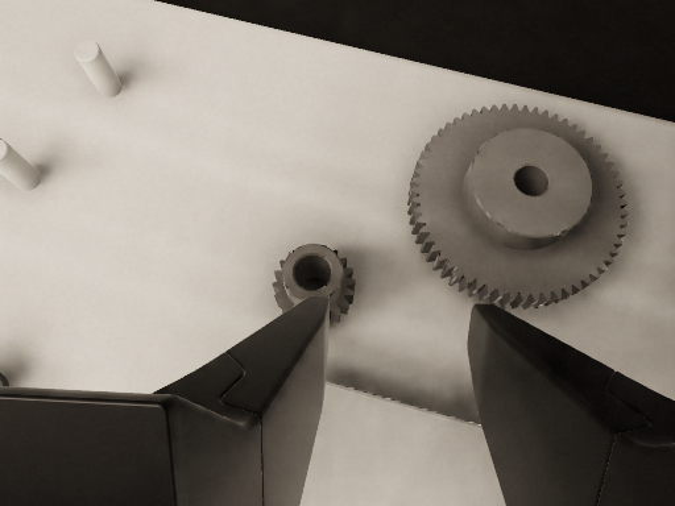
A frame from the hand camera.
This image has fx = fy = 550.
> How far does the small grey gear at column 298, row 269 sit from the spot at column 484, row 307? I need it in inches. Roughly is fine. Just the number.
2
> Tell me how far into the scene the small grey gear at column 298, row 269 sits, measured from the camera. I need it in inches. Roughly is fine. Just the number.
6
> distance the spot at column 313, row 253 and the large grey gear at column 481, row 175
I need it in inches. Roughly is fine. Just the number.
2
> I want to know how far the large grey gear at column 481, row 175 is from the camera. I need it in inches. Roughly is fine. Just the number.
6
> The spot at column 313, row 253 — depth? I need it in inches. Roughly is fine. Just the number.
6
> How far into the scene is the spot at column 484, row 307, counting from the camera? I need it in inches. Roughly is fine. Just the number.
4
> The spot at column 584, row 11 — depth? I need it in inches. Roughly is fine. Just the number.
8
